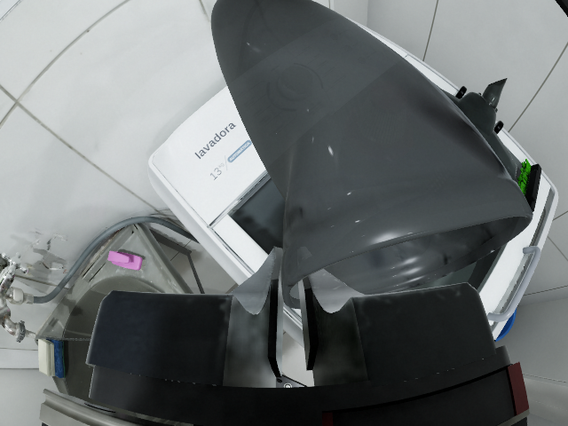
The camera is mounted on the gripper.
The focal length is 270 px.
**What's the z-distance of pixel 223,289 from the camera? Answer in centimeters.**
The distance from the camera to pixel 223,289 is 128.4 centimeters.

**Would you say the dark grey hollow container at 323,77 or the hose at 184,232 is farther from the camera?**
Ranking the dark grey hollow container at 323,77 and the hose at 184,232 by depth, the farther comes out as the hose.

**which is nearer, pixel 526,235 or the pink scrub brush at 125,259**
In this photo, of pixel 526,235 and the pink scrub brush at 125,259, the one closer to the camera is pixel 526,235.

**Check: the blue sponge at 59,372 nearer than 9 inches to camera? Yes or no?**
no

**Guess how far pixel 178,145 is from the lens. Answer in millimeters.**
The estimated depth of pixel 178,145 from the camera is 401 millimeters.

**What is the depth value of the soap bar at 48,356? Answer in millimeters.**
Along the camera's viewing axis, the soap bar at 48,356 is 418 millimeters out.

